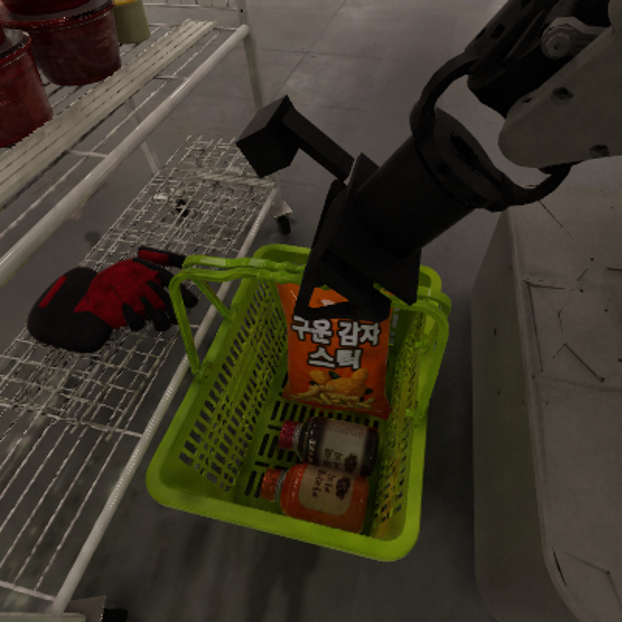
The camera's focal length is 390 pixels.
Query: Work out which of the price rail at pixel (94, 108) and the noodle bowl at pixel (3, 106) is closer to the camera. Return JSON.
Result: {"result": "noodle bowl"}
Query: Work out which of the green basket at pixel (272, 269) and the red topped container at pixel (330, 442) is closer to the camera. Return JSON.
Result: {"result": "green basket"}
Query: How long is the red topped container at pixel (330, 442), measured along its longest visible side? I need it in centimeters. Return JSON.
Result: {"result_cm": 11.1}
